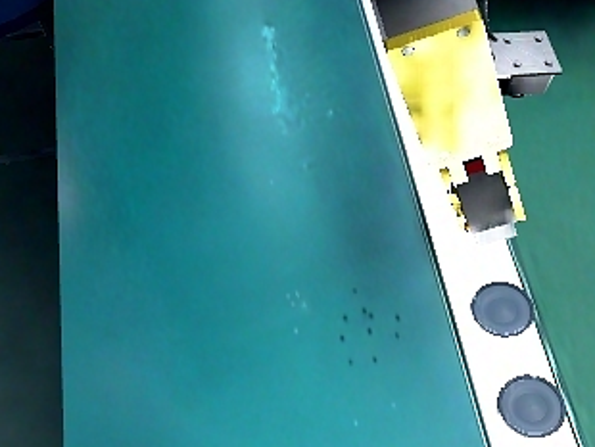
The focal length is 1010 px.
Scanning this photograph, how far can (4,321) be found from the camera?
4.754 ft

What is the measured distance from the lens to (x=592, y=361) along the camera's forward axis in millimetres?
574

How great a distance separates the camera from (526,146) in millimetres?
653

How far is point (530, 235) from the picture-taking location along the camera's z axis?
61.8 cm

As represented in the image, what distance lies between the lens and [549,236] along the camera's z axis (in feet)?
2.024

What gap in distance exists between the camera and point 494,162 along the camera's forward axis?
0.478m

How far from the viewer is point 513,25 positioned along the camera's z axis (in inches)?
27.92

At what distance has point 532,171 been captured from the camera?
64.3 centimetres
